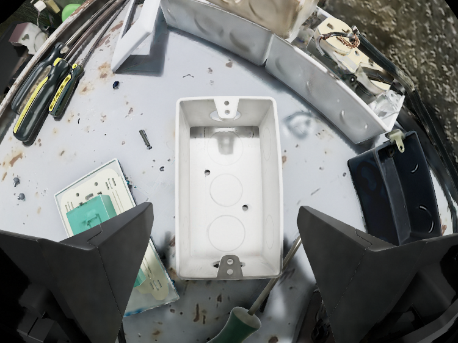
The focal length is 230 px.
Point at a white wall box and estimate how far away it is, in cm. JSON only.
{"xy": [215, 203], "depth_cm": 16.5}
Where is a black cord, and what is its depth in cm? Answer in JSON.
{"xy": [394, 72], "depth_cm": 9.9}
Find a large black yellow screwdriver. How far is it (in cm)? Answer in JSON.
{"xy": [39, 99], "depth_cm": 16.6}
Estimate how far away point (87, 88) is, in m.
0.183
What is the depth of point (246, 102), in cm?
12.8
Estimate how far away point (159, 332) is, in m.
0.164
